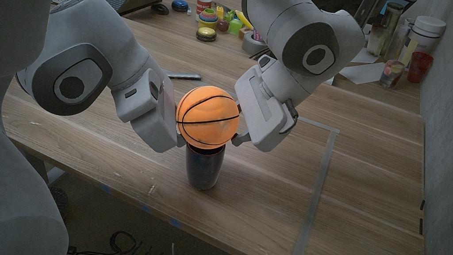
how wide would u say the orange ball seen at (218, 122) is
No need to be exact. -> 0.1 meters.
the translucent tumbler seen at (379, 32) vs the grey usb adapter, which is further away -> The translucent tumbler.
